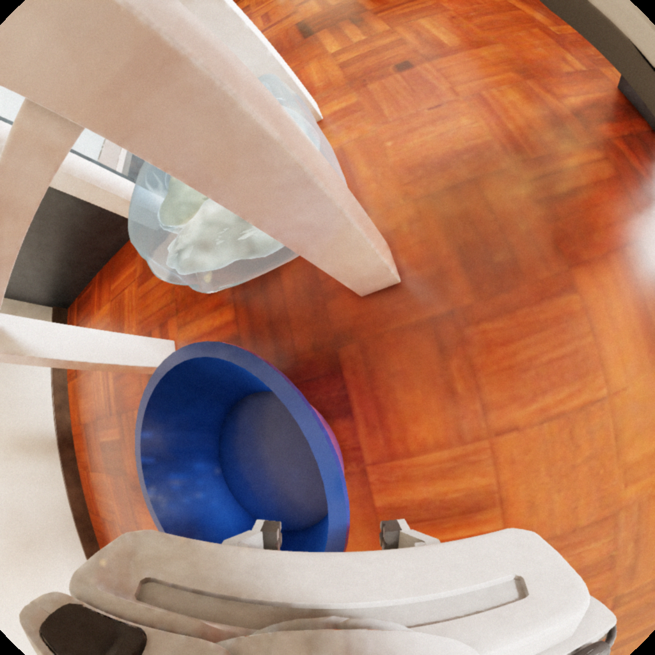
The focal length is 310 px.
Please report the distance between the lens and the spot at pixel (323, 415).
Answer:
around 31.7 centimeters
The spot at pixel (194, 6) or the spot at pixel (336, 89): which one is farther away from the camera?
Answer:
the spot at pixel (336, 89)
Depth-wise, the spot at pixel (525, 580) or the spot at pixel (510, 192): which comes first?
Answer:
the spot at pixel (525, 580)
